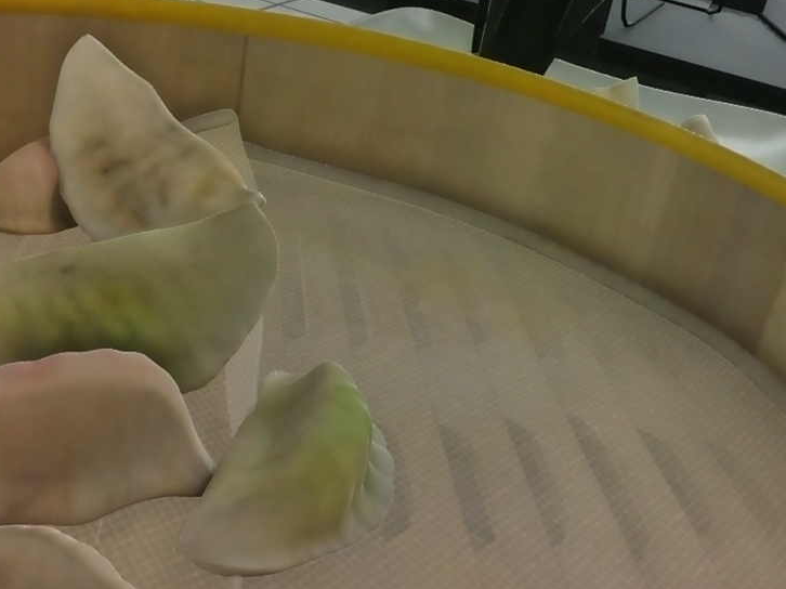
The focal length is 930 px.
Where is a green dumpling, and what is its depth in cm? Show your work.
Pixel: (283, 463)
Endpoints: (251, 577), (356, 388)
Apparent span = sqrt((356 - 251)**2 + (577 - 388)**2) = 216 px
Actual span ~ 3.2 cm
Distance from the camera = focal length * actual span / apparent span = 930 * 3.2 / 216 = 13.8 cm
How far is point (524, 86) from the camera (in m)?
0.242
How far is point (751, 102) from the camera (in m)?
0.809
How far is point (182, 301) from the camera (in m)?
0.163
